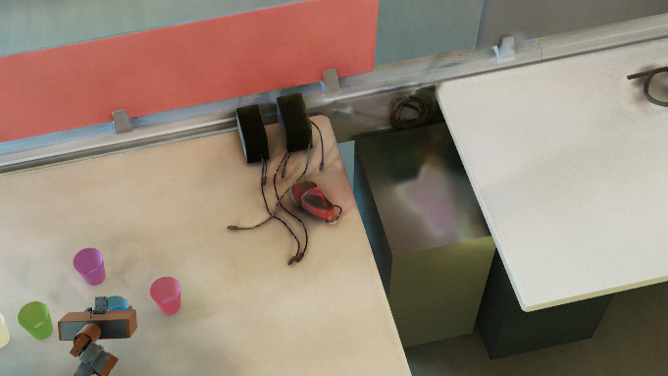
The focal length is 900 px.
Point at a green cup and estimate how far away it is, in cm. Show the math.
Pixel: (42, 327)
Endpoints: (23, 305), (51, 333)
Size in pixels = √((51 − 23)² + (333 − 305)²) = 40 px
Physical size ≈ 9.7 cm
Distance = focal length × physical size / size in pixels = 900 × 9.7 / 40 = 218.2 cm
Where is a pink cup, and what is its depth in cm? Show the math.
Pixel: (165, 299)
Endpoints: (165, 277), (165, 314)
Size in pixels = 314 − 277 = 37 px
Physical size ≈ 9.3 cm
Distance = focal length × physical size / size in pixels = 900 × 9.3 / 37 = 226.2 cm
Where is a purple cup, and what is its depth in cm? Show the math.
Pixel: (84, 263)
Endpoints: (80, 251), (103, 279)
Size in pixels = √((103 − 80)² + (279 − 251)²) = 36 px
Physical size ≈ 9.5 cm
Distance = focal length × physical size / size in pixels = 900 × 9.5 / 36 = 237.5 cm
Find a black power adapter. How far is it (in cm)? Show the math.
Pixel: (294, 126)
Endpoints: (287, 95), (302, 150)
Size in pixels = √((302 − 287)² + (150 − 95)²) = 57 px
Physical size ≈ 15.8 cm
Distance = focal length × physical size / size in pixels = 900 × 15.8 / 57 = 249.5 cm
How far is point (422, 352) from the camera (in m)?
2.990
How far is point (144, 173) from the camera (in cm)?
250.9
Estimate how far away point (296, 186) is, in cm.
241.2
